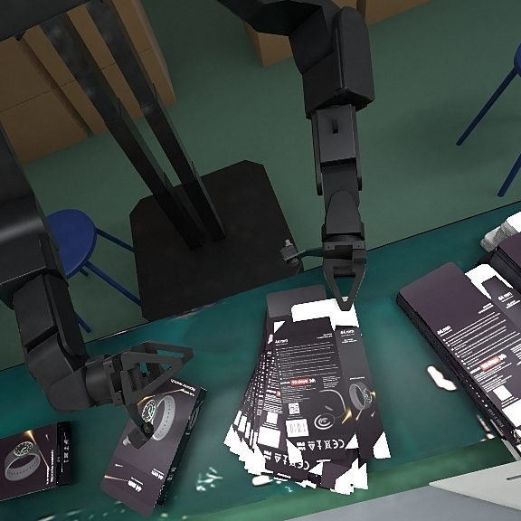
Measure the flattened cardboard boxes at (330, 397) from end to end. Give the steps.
True size ≈ 26.1 cm
Edge pixels: (315, 285), (339, 459)
Size in the image = √((339 - 315)² + (459 - 285)²) = 176 px
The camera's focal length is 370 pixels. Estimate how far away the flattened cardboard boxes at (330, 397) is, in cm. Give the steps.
Distance from the camera = focal length · true size / size in the image = 370 · 26.1 / 176 = 54.9 cm
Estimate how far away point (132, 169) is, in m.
2.10
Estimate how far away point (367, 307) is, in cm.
65.8
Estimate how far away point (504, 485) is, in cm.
15.3
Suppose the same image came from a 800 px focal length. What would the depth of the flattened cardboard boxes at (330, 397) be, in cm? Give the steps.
Distance from the camera = focal length · true size / size in the image = 800 · 26.1 / 176 = 118.6 cm
